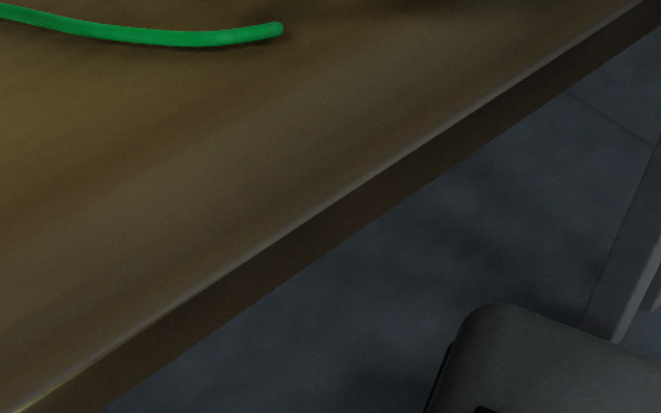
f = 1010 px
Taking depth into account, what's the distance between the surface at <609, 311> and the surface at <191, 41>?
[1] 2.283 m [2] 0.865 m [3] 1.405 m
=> 2
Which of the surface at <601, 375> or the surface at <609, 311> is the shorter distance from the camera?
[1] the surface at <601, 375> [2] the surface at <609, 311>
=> 1
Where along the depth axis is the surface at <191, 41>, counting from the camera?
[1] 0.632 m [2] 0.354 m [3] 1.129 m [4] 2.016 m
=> 2
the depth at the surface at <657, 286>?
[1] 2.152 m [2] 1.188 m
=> 2
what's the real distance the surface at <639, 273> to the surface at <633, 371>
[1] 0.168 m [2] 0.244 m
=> 1
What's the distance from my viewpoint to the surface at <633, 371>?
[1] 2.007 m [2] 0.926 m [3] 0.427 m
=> 2
